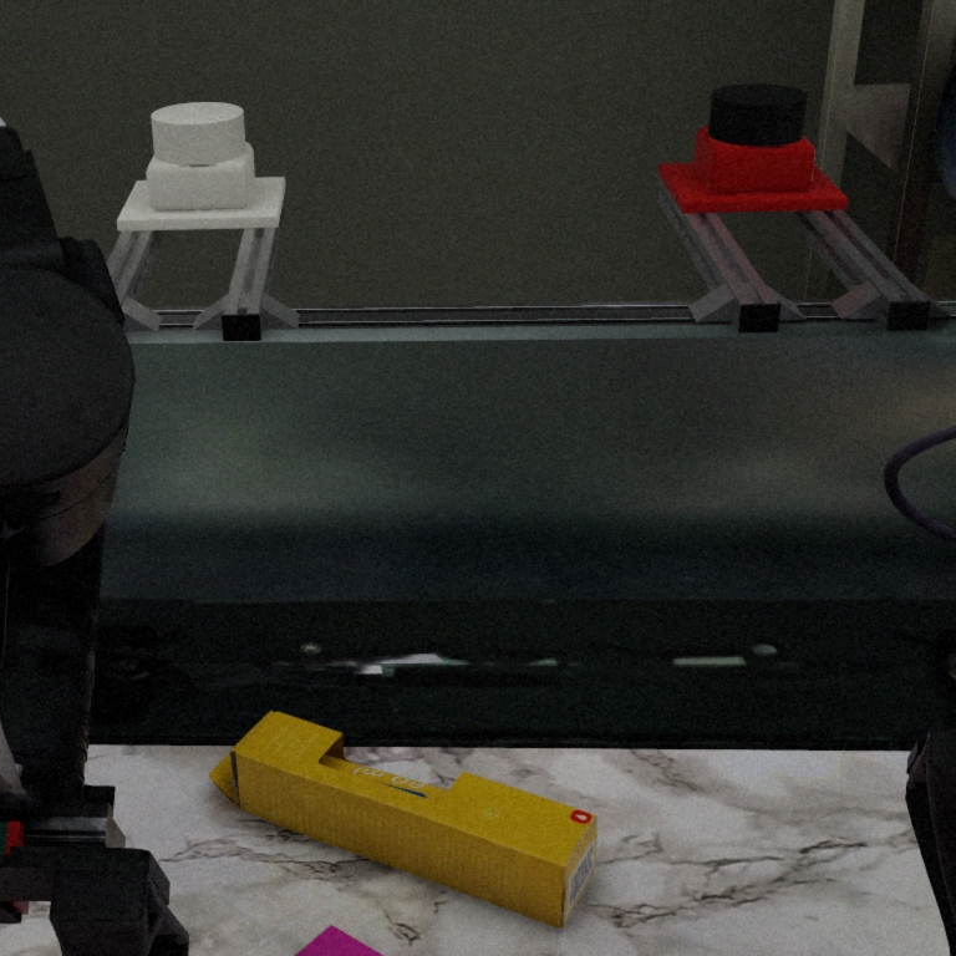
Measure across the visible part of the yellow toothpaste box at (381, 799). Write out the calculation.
True size ≈ 16.7 cm
Edge pixels: (235, 746), (591, 877)
Apparent size = √((591 - 235)² + (877 - 746)²) = 379 px
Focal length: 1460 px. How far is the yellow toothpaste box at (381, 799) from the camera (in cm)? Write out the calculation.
Depth = focal length · true size / apparent size = 1460 · 16.7 / 379 = 64.3 cm
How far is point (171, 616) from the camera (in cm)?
82.1
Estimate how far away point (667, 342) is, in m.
1.151
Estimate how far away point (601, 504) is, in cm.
92.3
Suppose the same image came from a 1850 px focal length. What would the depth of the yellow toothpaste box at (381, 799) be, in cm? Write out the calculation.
Depth = focal length · true size / apparent size = 1850 · 16.7 / 379 = 81.5 cm
